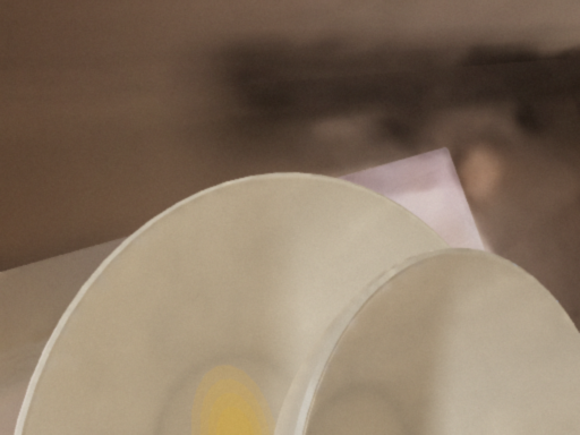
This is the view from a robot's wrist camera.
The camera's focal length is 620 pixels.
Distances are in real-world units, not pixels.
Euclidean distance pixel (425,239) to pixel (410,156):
116 mm
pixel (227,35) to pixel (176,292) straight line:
102 mm
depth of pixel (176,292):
192 mm
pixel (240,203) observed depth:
179 mm
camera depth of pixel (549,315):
152 mm
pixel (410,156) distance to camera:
314 mm
